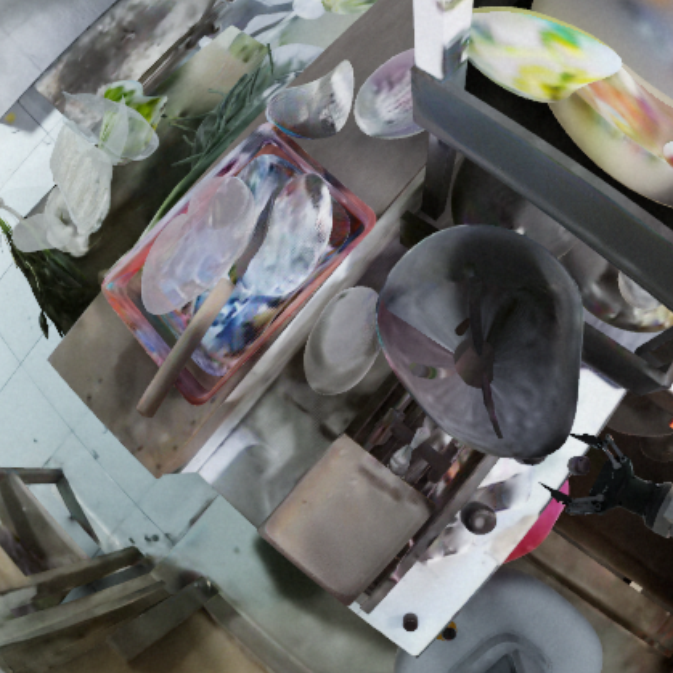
Tell me the distance between the red tray located at (262, 140) and the large pinkish-grey ellipsoid located at (617, 10).
566 mm

Distance from camera to the red tray located at (262, 140) minus distance to the square slab located at (333, 530): what is it?
118 mm

How much is the distance from the knife located at (199, 325) to the square slab located at (333, 530)?
334 mm

Camera-to-knife located at (199, 325) range?
768 mm

Can you tell how far the large pinkish-grey ellipsoid located at (617, 10) is from the camera?
558 mm

Depth to the point at (257, 87), please.
1053 mm

Compute the depth of the point at (606, 148) in camera coordinates.
556 mm

